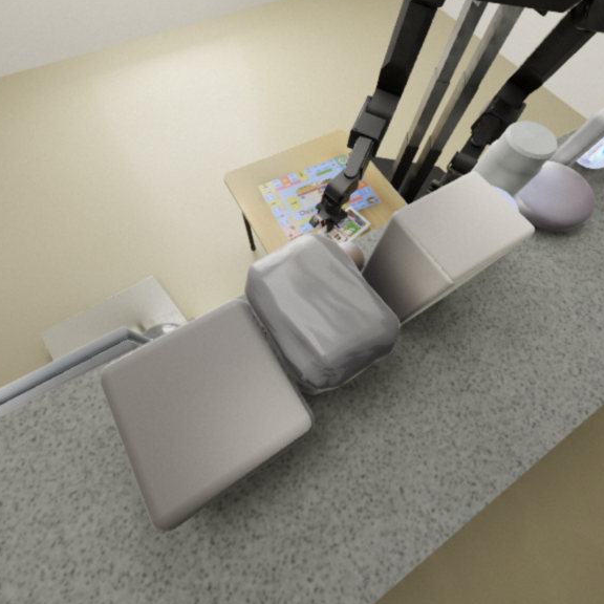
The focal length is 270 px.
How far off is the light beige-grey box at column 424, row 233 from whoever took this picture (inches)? about 12.2 inches
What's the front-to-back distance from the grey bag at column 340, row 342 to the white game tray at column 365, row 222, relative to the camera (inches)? about 29.0 inches
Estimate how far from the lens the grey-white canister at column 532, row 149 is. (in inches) about 15.3 inches
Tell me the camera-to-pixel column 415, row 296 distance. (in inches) about 14.2 inches
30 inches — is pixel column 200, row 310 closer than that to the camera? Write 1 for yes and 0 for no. 0
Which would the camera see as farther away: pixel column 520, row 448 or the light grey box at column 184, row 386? pixel column 520, row 448
